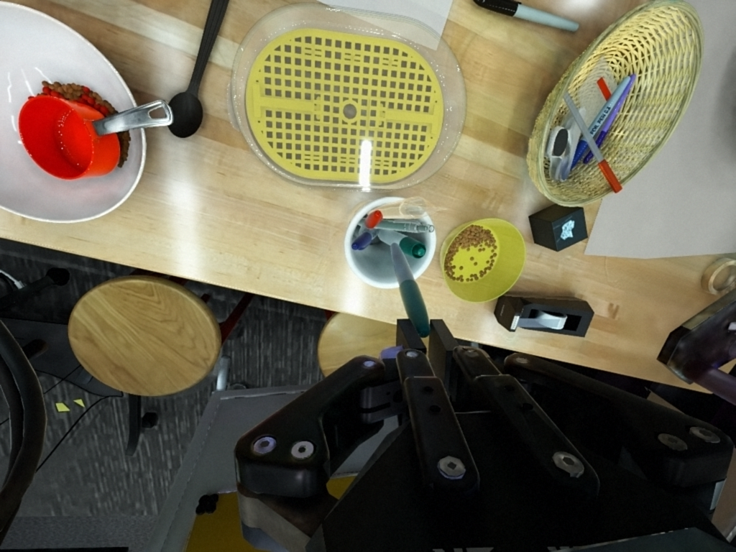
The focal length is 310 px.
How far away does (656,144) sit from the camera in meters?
0.39

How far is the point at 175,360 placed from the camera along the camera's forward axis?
786mm

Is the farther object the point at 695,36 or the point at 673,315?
the point at 673,315

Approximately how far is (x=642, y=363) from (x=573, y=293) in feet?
0.82

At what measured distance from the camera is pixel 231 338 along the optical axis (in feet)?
4.91

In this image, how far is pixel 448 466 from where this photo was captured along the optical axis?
6.7 centimetres

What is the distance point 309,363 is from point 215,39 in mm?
1460

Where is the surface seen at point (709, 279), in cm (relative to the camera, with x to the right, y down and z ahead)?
(59.5, 0.6, 54.7)

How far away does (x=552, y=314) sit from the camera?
0.48 meters

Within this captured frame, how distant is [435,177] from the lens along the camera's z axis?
0.42 metres

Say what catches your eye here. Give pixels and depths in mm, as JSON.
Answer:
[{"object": "yellow bowl", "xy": [495, 279], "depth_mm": 469}, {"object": "black tape dispenser", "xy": [523, 310], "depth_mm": 473}, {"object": "red measuring cup", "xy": [60, 126], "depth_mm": 322}, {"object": "yellow basket", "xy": [550, 111], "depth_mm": 354}, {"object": "clear plastic container", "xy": [384, 130], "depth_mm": 331}]

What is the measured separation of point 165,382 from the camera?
0.80 m

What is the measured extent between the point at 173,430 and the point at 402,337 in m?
1.94

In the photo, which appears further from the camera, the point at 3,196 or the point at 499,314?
the point at 499,314

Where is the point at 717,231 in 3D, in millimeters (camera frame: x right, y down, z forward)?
(589, -74, 529)

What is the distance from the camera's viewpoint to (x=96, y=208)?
31.6 centimetres

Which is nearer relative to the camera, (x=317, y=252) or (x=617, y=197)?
(x=317, y=252)

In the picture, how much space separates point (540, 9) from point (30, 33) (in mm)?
521
